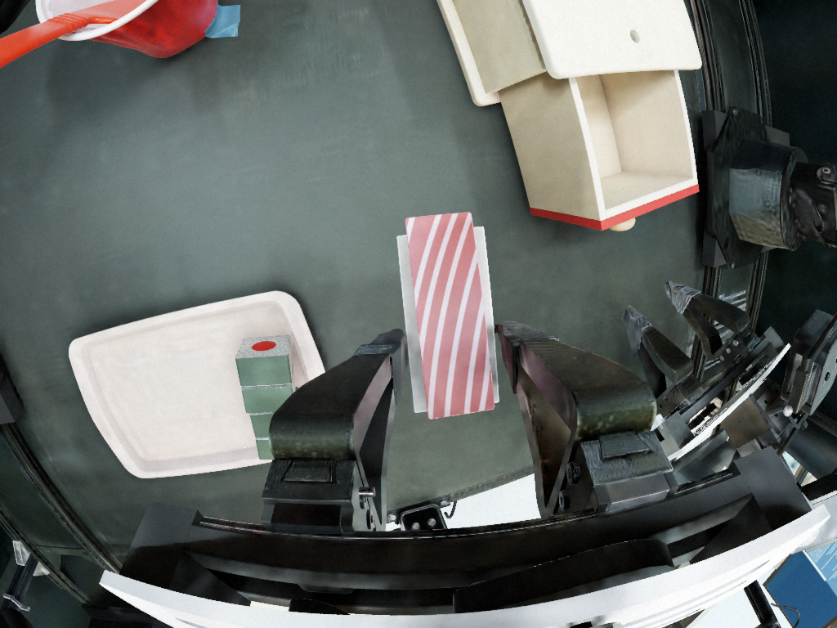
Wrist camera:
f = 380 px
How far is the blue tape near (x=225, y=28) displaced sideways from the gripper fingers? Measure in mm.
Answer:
152 millimetres left
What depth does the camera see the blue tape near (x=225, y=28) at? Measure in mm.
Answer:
188 millimetres
